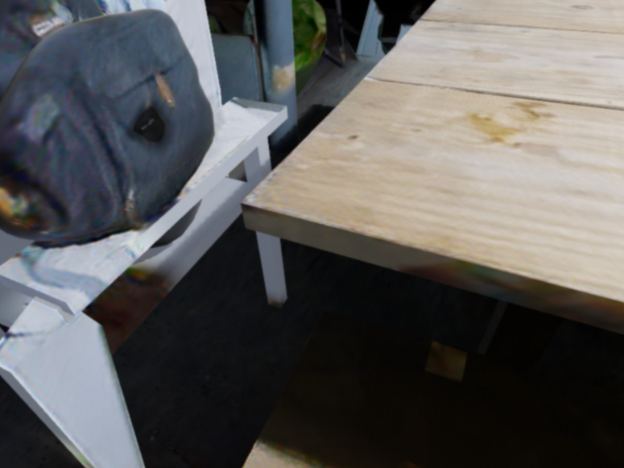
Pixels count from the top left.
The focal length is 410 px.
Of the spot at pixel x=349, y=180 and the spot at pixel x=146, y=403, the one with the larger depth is the spot at pixel x=146, y=403.
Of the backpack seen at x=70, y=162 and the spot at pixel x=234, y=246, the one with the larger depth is the spot at pixel x=234, y=246.
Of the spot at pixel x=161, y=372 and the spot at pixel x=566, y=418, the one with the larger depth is the spot at pixel x=161, y=372.
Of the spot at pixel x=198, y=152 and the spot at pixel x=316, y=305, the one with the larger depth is the spot at pixel x=316, y=305.
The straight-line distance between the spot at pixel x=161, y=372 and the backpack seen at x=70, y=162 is 74 centimetres.
